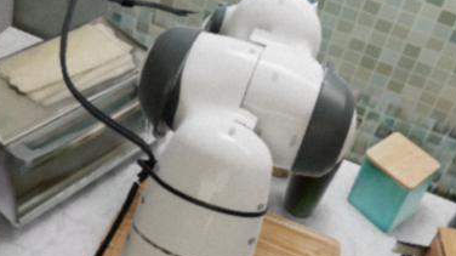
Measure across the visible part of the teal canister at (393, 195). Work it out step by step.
Real size ≈ 15.0 cm
Edges: (354, 179), (417, 206)
Size in the image = sqrt((417 - 354)^2 + (206 - 179)^2) = 69 px
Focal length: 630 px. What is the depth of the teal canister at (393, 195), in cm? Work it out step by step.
Distance from the camera = focal length * real size / size in the image = 630 * 15.0 / 69 = 137.0 cm
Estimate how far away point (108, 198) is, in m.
1.217
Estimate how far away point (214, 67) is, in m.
0.577
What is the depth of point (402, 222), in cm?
132.4
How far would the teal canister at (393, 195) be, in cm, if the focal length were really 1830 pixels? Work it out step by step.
Distance from the camera = focal length * real size / size in the image = 1830 * 15.0 / 69 = 397.8 cm
